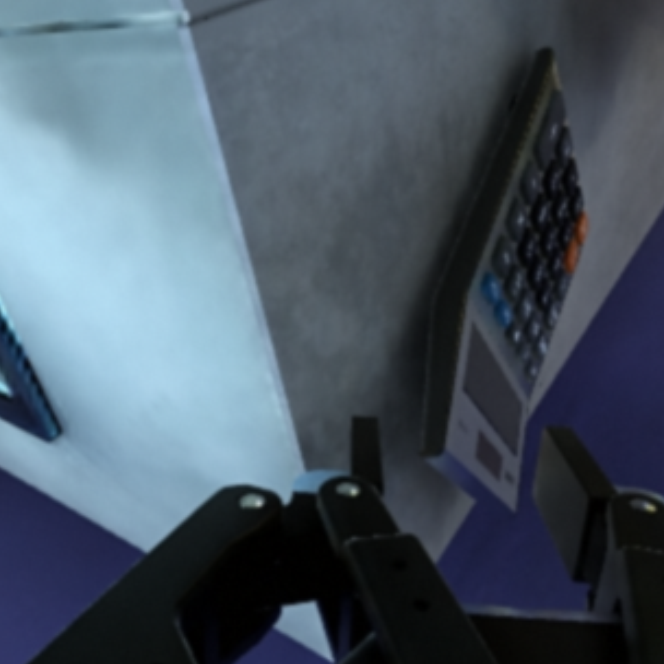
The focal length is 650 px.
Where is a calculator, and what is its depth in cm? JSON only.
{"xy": [479, 418], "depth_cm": 21.1}
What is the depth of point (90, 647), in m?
0.084
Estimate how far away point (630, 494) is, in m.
0.127
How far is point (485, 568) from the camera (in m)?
0.315
